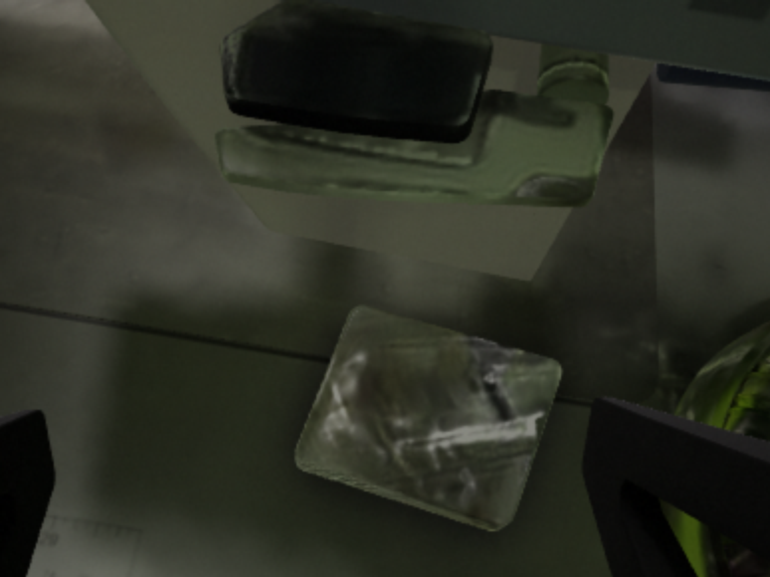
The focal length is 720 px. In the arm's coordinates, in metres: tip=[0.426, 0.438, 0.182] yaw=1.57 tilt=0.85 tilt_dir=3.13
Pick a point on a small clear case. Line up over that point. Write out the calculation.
Small clear case: at (450, 444)
Where the gripper would land: (318, 531)
Error right in the picture ≈ 0.038 m
Error up in the picture ≈ 0.022 m
Picture right, in the arm's axes = (cos(yaw), sin(yaw)) = (cos(1.57), sin(1.57)) = (0.001, 1.000)
Picture up, in the arm's axes = (-sin(yaw), cos(yaw)) = (-1.000, 0.001)
Move = error right × picture right + error up × picture up = 0.038 × (0.001, 1.000) + 0.022 × (-1.000, 0.001) = (-0.022, 0.038) m
New position = tip + move = (0.426, 0.438) + (-0.022, 0.038) = (0.404, 0.476) m
Distance to move = √((-0.022)² + 0.038²) = 0.044 m
Already lined up (within 0.02 m)? 0.044 ≥ 0.02, so no
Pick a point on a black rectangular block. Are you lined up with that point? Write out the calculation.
Black rectangular block: at (440, 140)
Where the gripper would land: (318, 531)
Error right in the picture ≈ 0.021 m
Error up in the picture ≈ 0.048 m
Picture right, in the arm's axes = (cos(yaw), sin(yaw)) = (cos(1.57), sin(1.57)) = (0.001, 1.000)
Picture up, in the arm's axes = (-sin(yaw), cos(yaw)) = (-1.000, 0.001)
Move = error right × picture right + error up × picture up = 0.021 × (0.001, 1.000) + 0.048 × (-1.000, 0.001) = (-0.048, 0.021) m
New position = tip + move = (0.426, 0.438) + (-0.048, 0.021) = (0.378, 0.459) m
Distance to move = √((-0.048)² + 0.021²) = 0.052 m
Lined up (within 0.02 m)? 0.052 ≥ 0.02, so no
